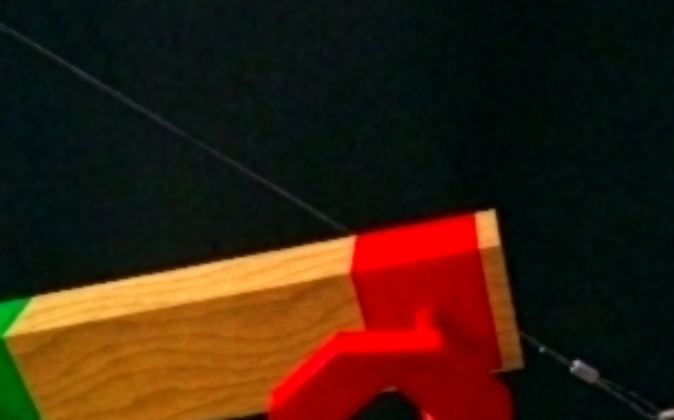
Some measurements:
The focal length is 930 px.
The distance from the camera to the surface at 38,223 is 35.3 cm.
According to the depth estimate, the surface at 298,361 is 22.5 cm from the camera.
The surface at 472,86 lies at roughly 32.4 cm from the camera.
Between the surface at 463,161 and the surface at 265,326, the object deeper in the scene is the surface at 463,161.
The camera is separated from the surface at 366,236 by 23.0 cm.
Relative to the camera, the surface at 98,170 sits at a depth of 34.4 cm.
